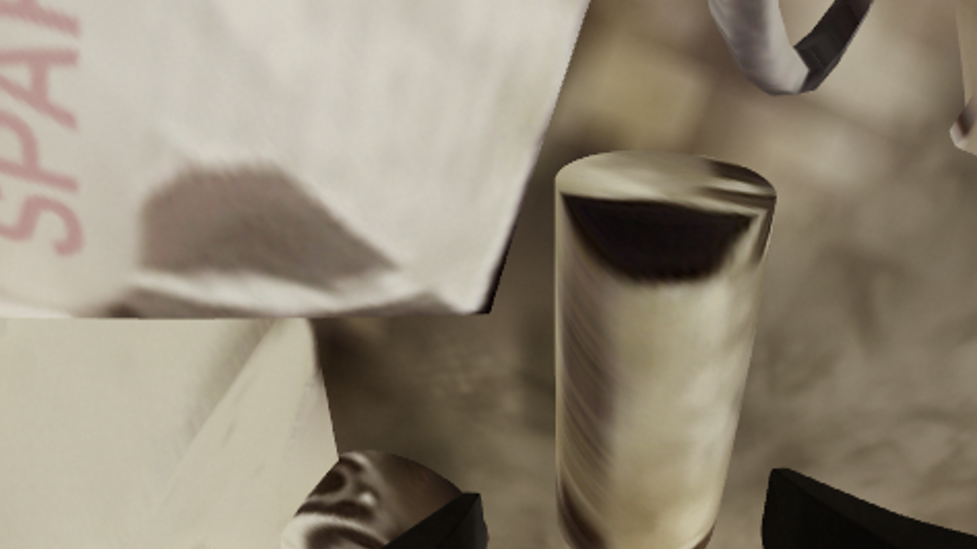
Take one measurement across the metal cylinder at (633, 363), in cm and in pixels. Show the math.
Actual size ≈ 2.9 cm
Opposite edges: (556, 363), (749, 363)
Size in pixels = 749 - 556 = 193 px
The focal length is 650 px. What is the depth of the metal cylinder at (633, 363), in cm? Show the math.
Distance = focal length * actual size / size in pixels = 650 * 2.9 / 193 = 9.8 cm
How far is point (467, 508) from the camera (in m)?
0.088
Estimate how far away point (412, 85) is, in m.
0.064
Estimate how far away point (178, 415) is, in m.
0.091
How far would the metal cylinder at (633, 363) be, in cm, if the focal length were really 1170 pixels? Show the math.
Distance = focal length * actual size / size in pixels = 1170 * 2.9 / 193 = 17.6 cm
